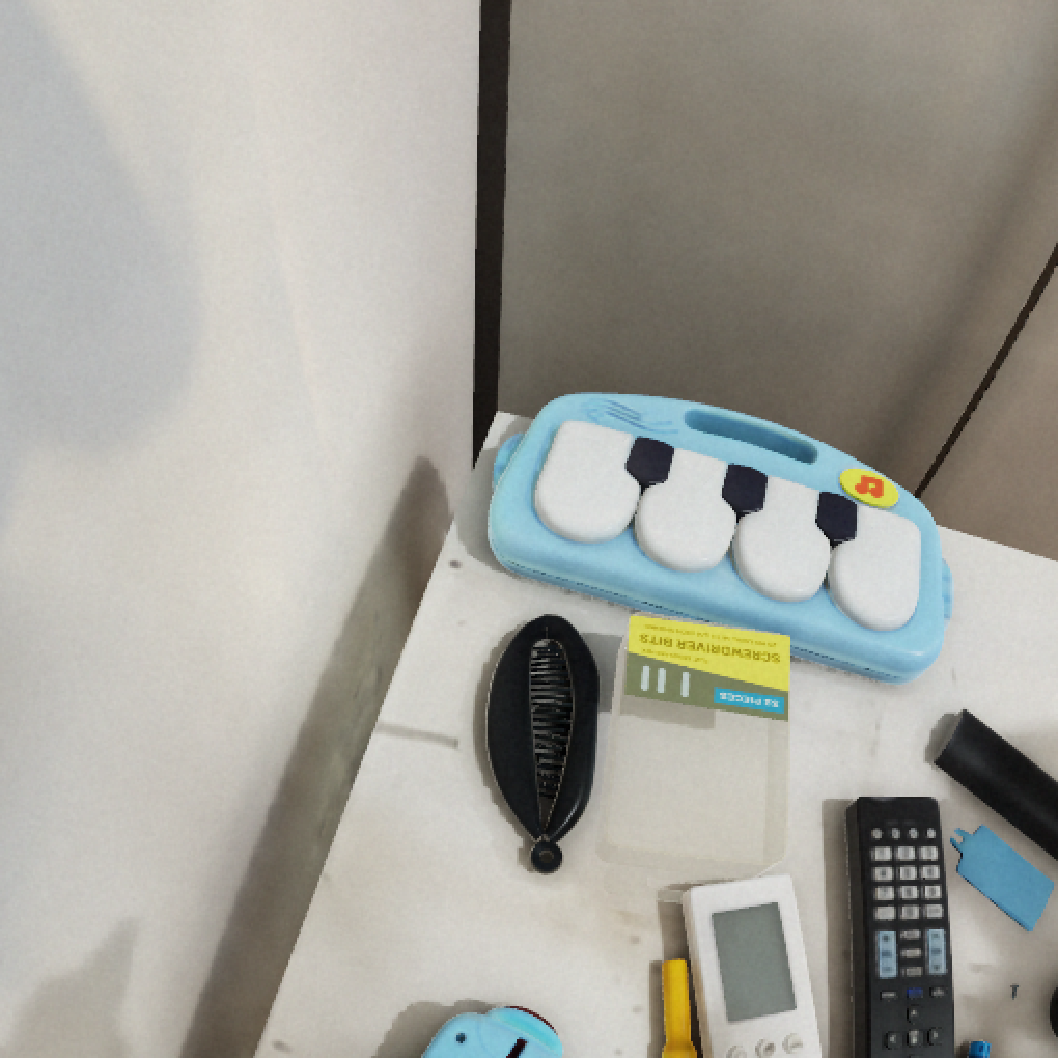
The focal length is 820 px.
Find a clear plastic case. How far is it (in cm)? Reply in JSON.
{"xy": [695, 747], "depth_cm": 35.7}
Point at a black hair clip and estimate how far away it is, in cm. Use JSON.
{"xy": [509, 679], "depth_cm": 40.0}
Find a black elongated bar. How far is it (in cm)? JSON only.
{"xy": [1019, 778], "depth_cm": 37.0}
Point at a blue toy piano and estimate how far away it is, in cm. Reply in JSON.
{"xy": [610, 461], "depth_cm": 44.1}
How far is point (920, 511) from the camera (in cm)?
44.3
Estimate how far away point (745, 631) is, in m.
0.39
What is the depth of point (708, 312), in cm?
59.2
